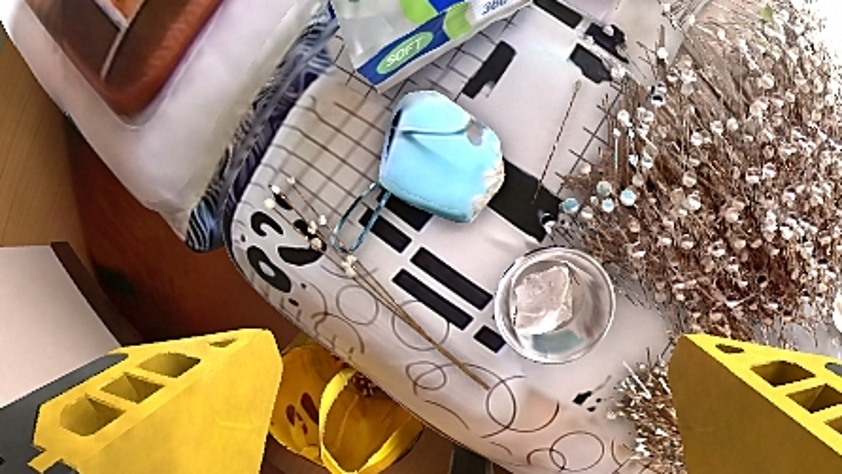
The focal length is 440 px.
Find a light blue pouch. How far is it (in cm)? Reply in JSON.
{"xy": [435, 142], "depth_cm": 31.7}
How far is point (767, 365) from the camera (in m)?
0.070
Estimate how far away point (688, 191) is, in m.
0.295
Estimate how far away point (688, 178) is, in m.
0.272
